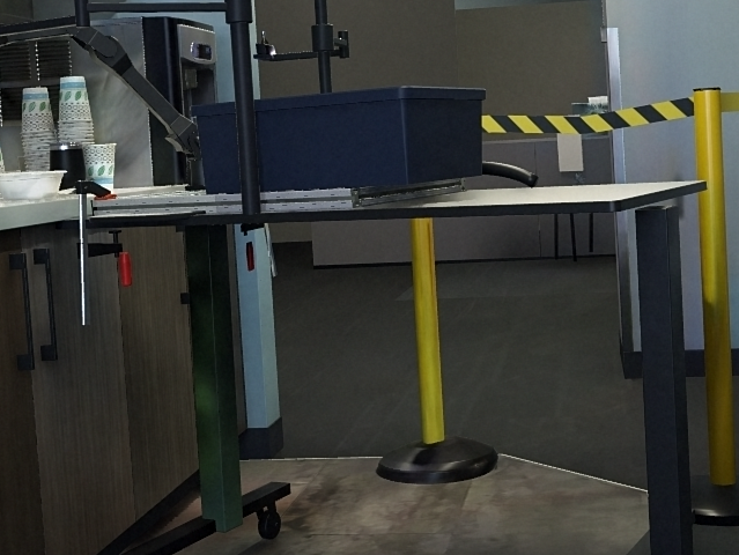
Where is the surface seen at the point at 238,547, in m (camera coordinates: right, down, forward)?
(-0.309, 0.641, 2.982)

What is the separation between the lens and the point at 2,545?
2279 mm

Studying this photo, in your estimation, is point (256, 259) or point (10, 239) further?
point (256, 259)

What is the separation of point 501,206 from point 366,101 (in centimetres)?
32.4

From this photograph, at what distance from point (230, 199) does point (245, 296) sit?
4.618ft

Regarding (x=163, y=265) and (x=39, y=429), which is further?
(x=163, y=265)

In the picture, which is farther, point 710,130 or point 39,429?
point 710,130

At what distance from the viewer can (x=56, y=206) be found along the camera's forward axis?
2.483 meters

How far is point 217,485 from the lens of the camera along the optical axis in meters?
2.750

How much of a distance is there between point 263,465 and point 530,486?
860mm

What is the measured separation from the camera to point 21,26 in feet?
7.448

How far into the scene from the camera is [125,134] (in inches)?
128.68

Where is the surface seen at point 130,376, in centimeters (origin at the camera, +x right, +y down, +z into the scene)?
(-55.2, 22.8, 289.5)

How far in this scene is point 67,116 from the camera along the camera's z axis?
317.7cm

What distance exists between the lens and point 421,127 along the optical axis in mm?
2217

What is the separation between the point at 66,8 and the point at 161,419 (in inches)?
55.43

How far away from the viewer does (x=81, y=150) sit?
304.7 cm
